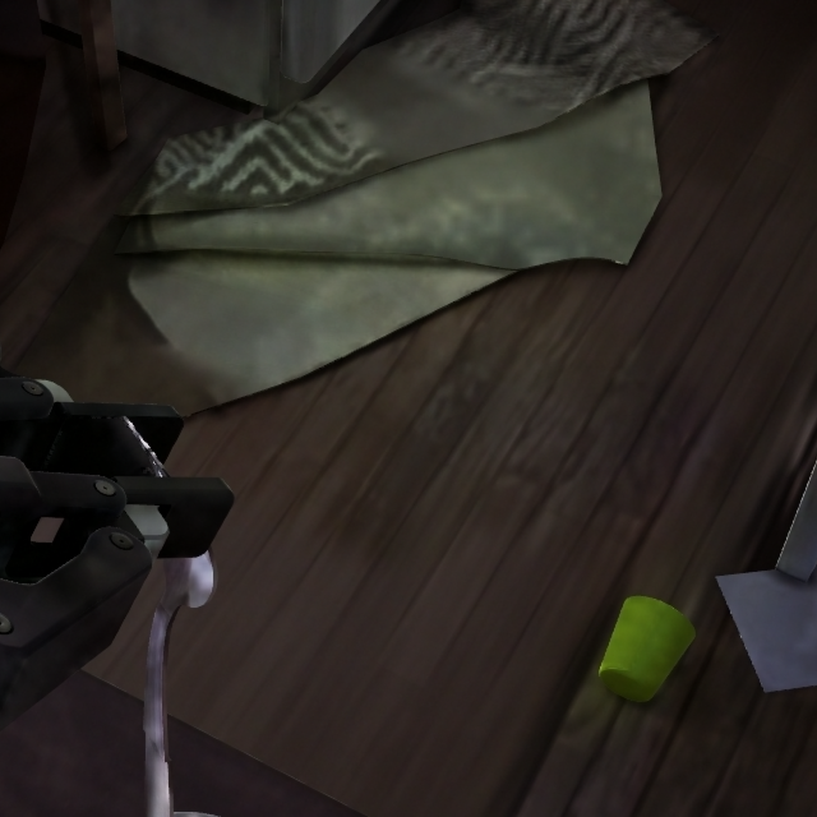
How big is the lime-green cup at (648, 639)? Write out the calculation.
Real size ≈ 10.3 cm
Edges: (621, 695), (667, 604)
Size in the image = √((667 - 621)² + (695 - 604)²) = 102 px
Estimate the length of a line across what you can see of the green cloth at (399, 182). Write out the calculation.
Real size ≈ 84.7 cm
Edges: (58, 301), (649, 96)
Size in the image = √((649 - 58)² + (301 - 96)²) = 626 px
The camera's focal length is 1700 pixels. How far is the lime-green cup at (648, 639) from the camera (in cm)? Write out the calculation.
Distance from the camera = focal length · real size / size in the image = 1700 · 10.3 / 102 = 171.7 cm
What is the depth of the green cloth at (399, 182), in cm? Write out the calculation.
Distance from the camera = focal length · real size / size in the image = 1700 · 84.7 / 626 = 230.0 cm
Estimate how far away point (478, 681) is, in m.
1.732
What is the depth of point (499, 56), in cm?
229.9
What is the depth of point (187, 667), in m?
1.753
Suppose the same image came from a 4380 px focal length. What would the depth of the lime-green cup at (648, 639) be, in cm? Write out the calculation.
Distance from the camera = focal length · real size / size in the image = 4380 · 10.3 / 102 = 442.3 cm
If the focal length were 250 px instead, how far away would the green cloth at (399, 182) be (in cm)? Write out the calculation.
Distance from the camera = focal length · real size / size in the image = 250 · 84.7 / 626 = 33.8 cm
